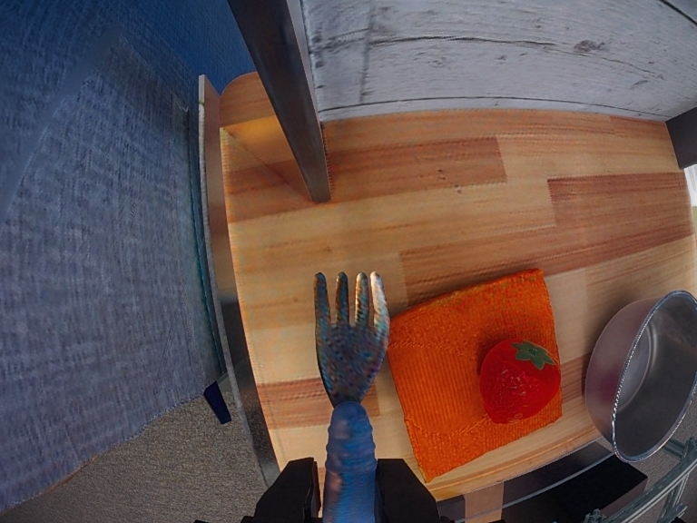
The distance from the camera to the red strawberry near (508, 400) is 12 cm.
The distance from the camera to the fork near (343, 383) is 11 cm.
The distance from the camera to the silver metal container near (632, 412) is 15 cm.
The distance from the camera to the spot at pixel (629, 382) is 16 cm.
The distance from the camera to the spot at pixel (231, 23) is 31 cm.
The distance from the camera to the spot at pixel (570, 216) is 16 cm.
